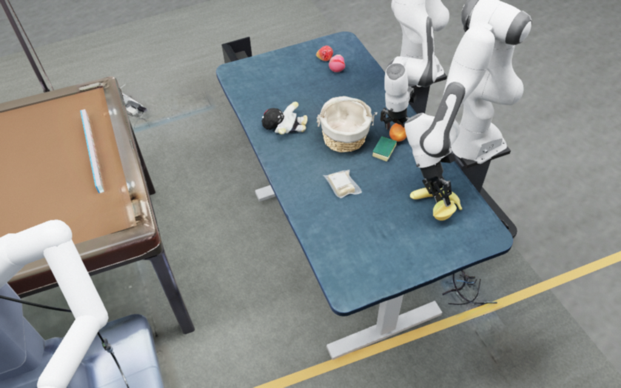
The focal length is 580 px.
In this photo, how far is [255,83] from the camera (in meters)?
2.629

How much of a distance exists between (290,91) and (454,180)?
845mm

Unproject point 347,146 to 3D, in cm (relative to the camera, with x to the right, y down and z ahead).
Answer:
(15.0, -19.1, 231.1)

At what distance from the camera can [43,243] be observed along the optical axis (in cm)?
151.5

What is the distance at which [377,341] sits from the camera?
8.790 feet

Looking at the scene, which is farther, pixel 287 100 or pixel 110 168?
pixel 287 100

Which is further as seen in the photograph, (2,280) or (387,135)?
(387,135)

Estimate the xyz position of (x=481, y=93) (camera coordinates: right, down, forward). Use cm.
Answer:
(61.0, -35.8, 205.5)

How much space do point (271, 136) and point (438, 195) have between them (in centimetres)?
74.7

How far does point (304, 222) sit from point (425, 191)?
472 millimetres

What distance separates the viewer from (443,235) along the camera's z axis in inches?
82.30

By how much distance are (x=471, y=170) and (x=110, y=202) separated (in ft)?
4.718

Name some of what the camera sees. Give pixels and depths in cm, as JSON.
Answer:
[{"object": "bread bag", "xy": [342, 183], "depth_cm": 219.3}, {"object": "white lined basket", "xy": [347, 125], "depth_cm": 241.7}, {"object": "yellow fruit", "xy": [441, 208], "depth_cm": 206.9}]

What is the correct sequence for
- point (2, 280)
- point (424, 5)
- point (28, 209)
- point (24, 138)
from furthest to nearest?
point (24, 138), point (28, 209), point (424, 5), point (2, 280)

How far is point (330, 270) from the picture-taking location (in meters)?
2.007

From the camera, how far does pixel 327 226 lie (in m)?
2.125

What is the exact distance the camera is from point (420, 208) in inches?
85.42

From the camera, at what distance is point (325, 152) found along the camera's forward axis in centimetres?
235.6
